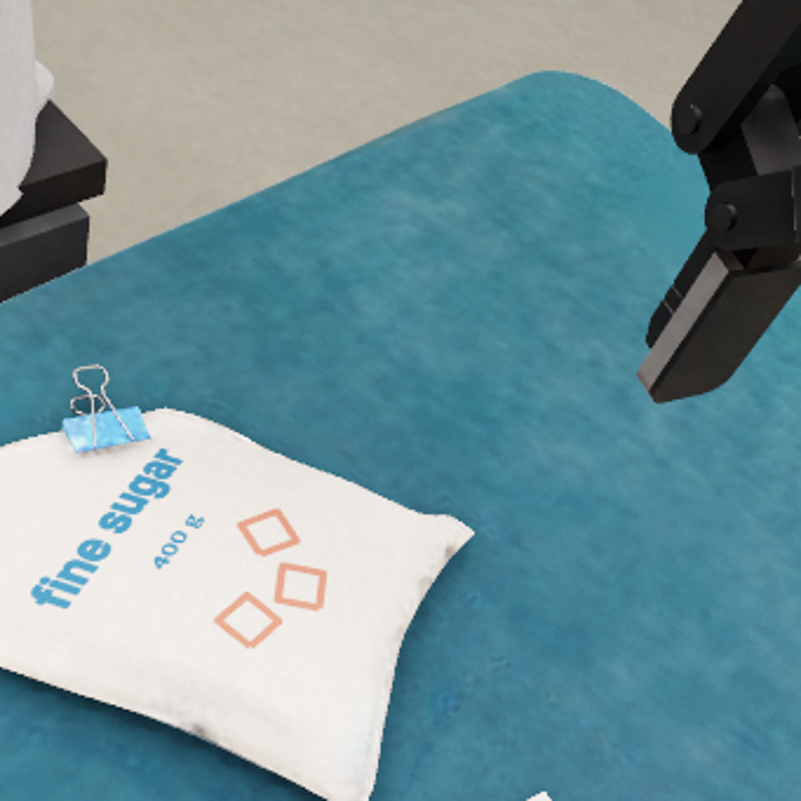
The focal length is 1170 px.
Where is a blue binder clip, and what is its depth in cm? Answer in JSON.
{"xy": [102, 438], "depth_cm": 48.4}
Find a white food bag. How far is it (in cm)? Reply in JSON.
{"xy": [57, 574], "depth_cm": 44.1}
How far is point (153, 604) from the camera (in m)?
0.435
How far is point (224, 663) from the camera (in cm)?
42.6
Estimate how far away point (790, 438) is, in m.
0.655
